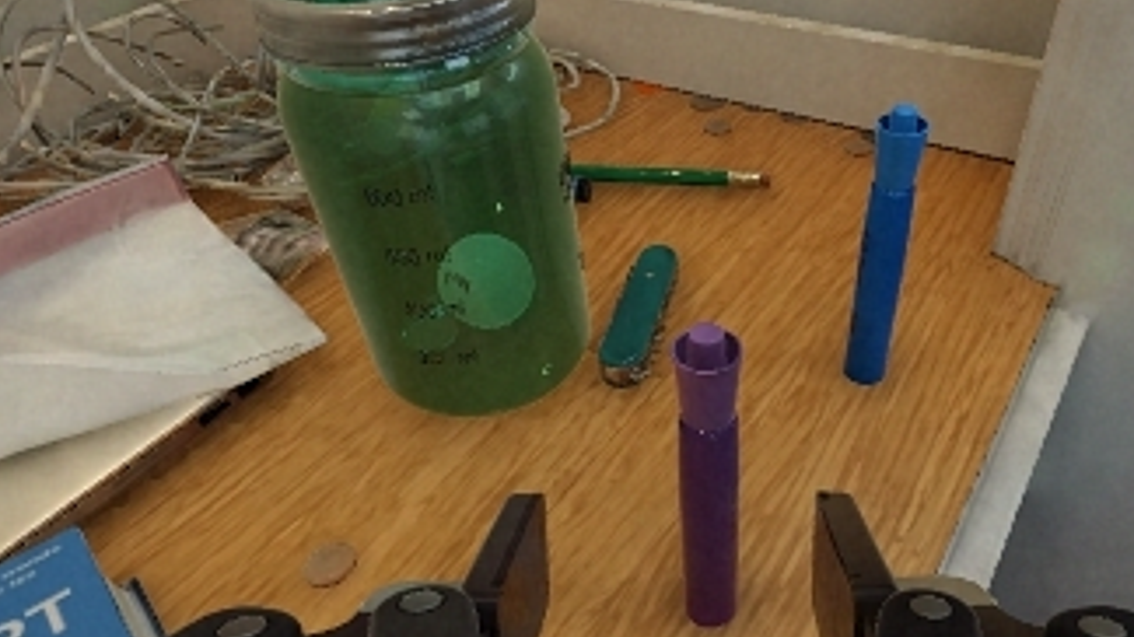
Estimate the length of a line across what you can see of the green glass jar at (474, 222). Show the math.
Physical size ≈ 8.7 cm
Edges: (329, 244), (573, 208)
Size in pixels = √((573 − 329)² + (244 − 208)²) = 247 px
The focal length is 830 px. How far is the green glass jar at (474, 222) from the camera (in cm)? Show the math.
Distance = focal length × physical size ÷ size in pixels = 830 × 8.7 ÷ 247 = 29.2 cm
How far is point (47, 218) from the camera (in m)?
0.36
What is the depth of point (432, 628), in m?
0.09
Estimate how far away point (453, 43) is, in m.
0.24
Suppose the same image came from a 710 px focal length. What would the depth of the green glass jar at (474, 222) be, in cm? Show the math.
Distance = focal length × physical size ÷ size in pixels = 710 × 8.7 ÷ 247 = 25.0 cm
